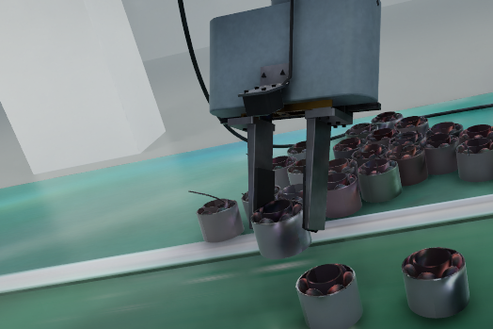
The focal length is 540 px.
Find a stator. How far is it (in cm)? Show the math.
Location: (269, 229)
Endpoints: (273, 200), (288, 257)
Apparent span = √((288 - 273)² + (257 - 200)²) = 59 px
Physical span ≈ 5.1 cm
Distance from the camera = focal length × physical span / apparent span = 540 × 5.1 / 59 = 46.7 cm
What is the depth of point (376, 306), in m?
0.411
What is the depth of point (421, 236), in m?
0.496
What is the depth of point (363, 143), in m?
0.679
